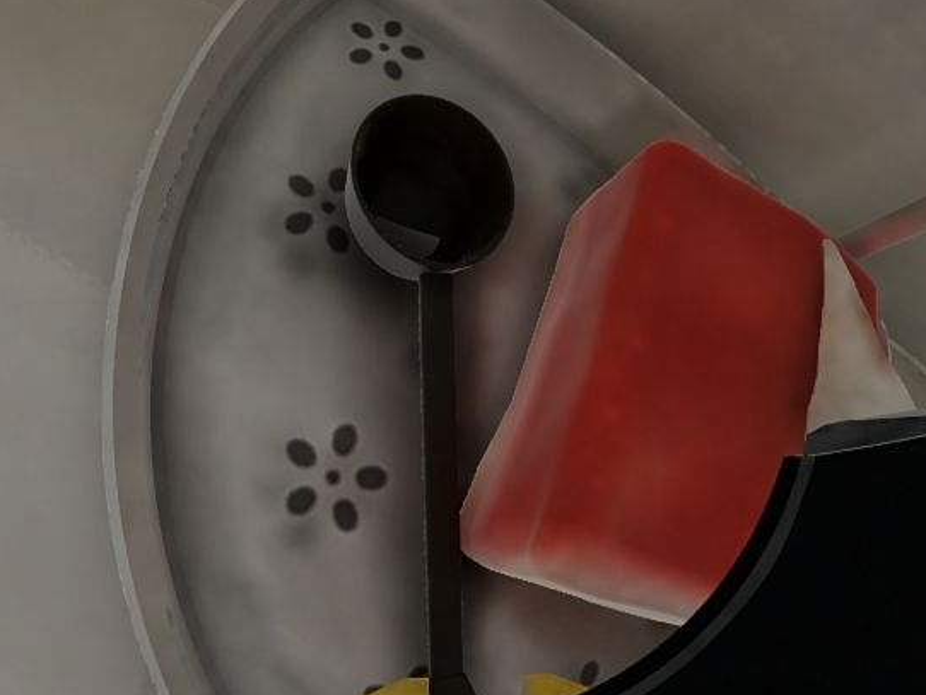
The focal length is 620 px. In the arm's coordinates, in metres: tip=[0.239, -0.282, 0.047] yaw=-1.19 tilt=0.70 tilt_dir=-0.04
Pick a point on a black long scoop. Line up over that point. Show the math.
Black long scoop: at (392, 173)
Where the gripper would land: (409, 642)
Offset right in the picture ≈ -0.006 m
Offset up in the picture ≈ 0.120 m
Picture right, in the arm's axes = (cos(yaw), sin(yaw)) = (cos(-1.19), sin(-1.19)) = (0.372, -0.928)
Picture up, in the arm's axes = (-sin(yaw), cos(yaw)) = (0.928, 0.372)
Move = offset right × picture right + offset up × picture up = -0.006 × (0.372, -0.928) + 0.120 × (0.928, 0.372) = (0.109, 0.050) m
New position = tip + move = (0.239, -0.282) + (0.109, 0.050) = (0.348, -0.232) m
Distance to move = √(0.109² + 0.050²) = 0.120 m
Lined up before moving (within 0.02 m)? 0.120 ≥ 0.02, so no
